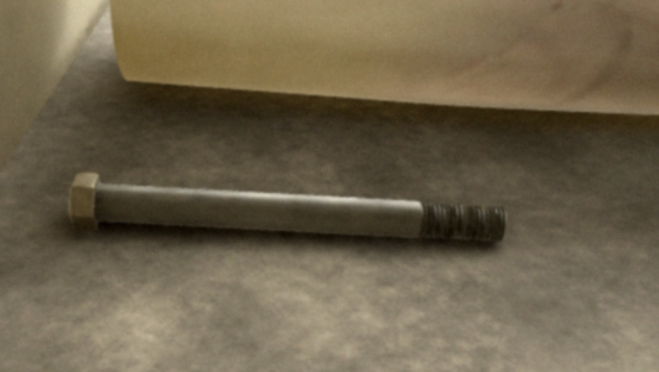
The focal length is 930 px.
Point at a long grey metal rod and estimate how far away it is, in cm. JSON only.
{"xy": [443, 221], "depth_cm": 52.0}
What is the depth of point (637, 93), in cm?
62.8
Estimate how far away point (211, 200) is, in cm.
51.2
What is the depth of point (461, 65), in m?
0.603
